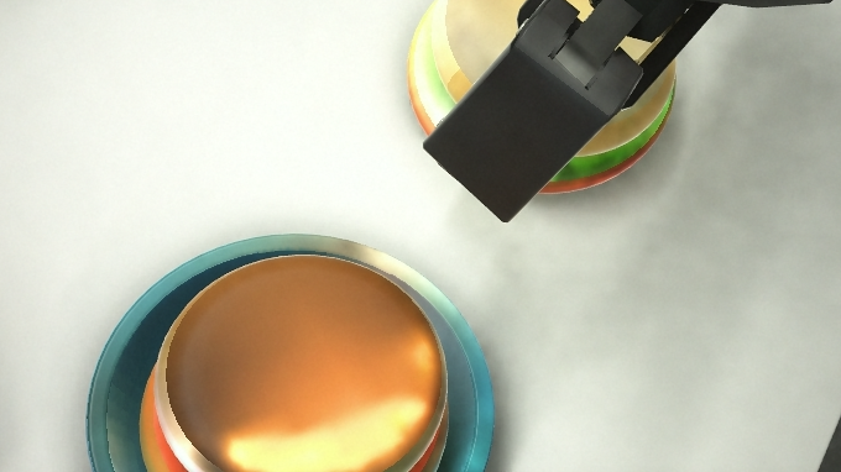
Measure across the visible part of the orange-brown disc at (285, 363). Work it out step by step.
Physical size ≈ 6.7 cm
Endpoints: (157, 363), (444, 363)
Apparent size = 444 - 157 = 287 px
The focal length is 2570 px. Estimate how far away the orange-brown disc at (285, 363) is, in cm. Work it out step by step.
Distance = focal length · physical size / apparent size = 2570 · 6.7 / 287 = 60.0 cm
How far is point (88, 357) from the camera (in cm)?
63.3
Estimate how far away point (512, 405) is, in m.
0.647
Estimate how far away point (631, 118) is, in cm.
66.3
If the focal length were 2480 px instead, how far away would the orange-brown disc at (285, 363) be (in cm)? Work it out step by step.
Distance = focal length · physical size / apparent size = 2480 · 6.7 / 287 = 57.9 cm
